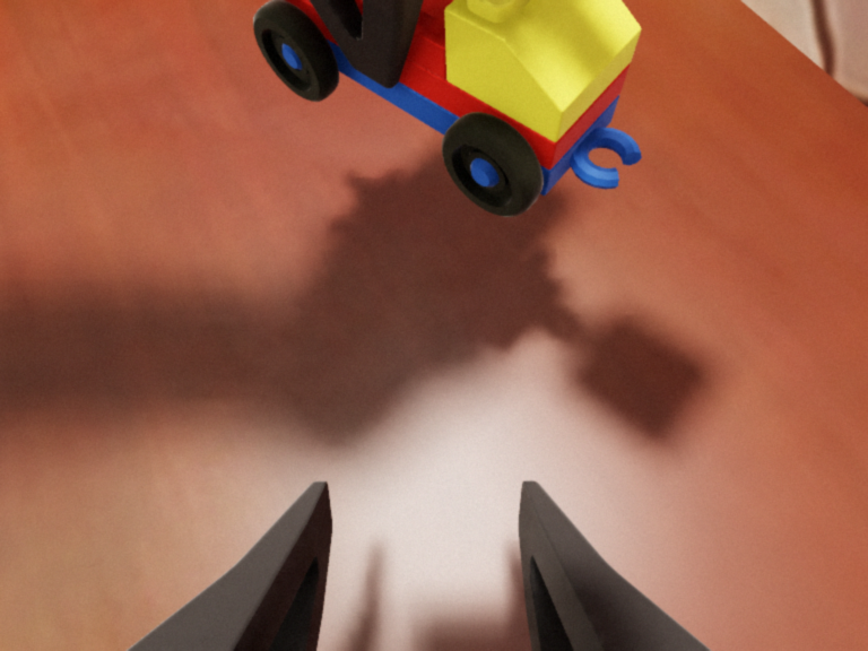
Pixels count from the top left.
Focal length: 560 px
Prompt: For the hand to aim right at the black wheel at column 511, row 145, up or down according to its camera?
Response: up

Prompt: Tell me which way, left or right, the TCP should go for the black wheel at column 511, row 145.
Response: right

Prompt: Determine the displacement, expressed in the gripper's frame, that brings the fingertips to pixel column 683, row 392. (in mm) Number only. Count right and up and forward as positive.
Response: +96, -33, +86

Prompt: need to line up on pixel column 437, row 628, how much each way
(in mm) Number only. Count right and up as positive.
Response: +3, -85

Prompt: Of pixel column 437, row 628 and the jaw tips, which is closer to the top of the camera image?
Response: the jaw tips

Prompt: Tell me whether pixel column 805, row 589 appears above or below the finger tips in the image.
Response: below

